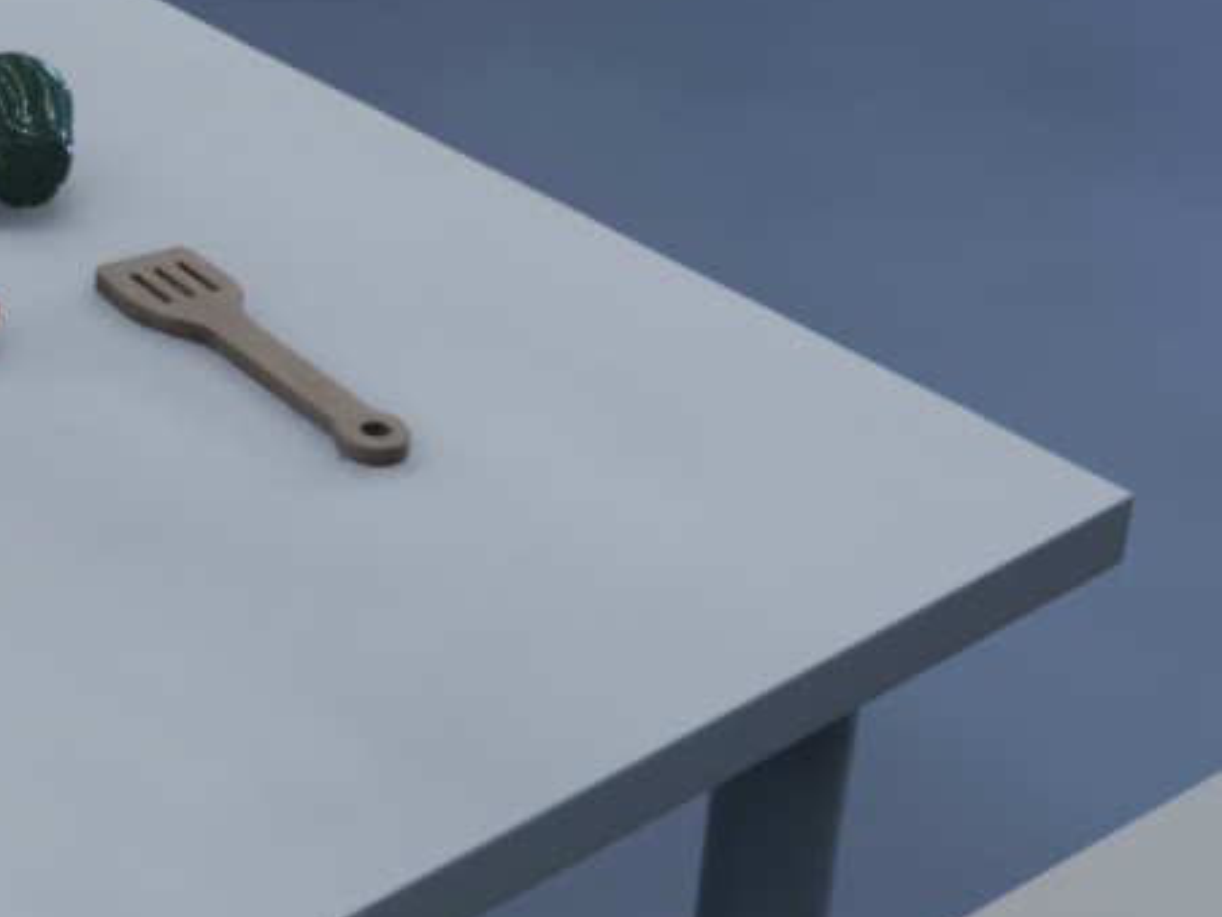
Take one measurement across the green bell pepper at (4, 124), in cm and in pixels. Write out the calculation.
Physical span ≈ 5.4 cm
Edges: (4, 51), (4, 205)
Span in pixels = 205 - 51 = 154 px
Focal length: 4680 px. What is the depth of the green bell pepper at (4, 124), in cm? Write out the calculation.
Distance from the camera = focal length * physical span / span in pixels = 4680 * 5.4 / 154 = 164.1 cm
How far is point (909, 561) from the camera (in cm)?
138.8
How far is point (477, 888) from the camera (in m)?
1.25
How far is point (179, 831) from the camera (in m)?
1.24
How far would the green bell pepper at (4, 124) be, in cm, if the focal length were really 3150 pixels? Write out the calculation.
Distance from the camera = focal length * physical span / span in pixels = 3150 * 5.4 / 154 = 110.5 cm
